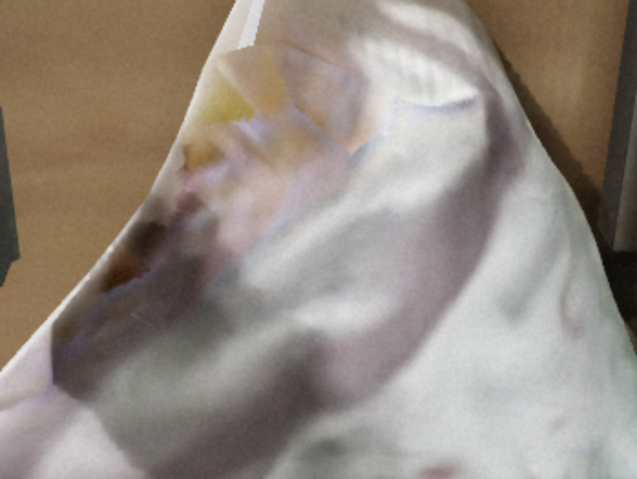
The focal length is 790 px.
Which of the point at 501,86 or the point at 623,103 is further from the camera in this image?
the point at 623,103

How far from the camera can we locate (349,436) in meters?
0.106

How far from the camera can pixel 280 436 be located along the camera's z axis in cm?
10.5

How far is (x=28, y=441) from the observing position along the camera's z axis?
0.308ft

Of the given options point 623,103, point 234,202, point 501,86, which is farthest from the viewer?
point 623,103

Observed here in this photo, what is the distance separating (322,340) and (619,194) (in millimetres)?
76

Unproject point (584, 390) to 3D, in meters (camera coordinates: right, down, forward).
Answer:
(0.044, 0.025, 0.125)

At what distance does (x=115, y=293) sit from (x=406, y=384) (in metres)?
0.040

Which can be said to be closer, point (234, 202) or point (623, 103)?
point (234, 202)

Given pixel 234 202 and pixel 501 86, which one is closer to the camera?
pixel 234 202

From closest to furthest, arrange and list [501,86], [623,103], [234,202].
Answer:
1. [234,202]
2. [501,86]
3. [623,103]

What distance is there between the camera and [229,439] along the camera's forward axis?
101mm

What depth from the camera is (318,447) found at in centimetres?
10.8

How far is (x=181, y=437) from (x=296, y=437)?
16 mm

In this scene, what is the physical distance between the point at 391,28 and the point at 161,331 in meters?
0.058

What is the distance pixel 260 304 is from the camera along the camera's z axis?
0.319 feet

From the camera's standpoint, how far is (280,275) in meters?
0.097

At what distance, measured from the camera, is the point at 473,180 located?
0.104 m

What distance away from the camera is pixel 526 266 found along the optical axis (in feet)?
0.371

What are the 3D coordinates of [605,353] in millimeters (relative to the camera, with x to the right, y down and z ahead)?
(50, 20, 132)

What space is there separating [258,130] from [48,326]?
0.034m

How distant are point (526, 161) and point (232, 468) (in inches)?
2.37

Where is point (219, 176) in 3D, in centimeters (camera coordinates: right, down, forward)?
(-1.2, -0.8, 9.8)
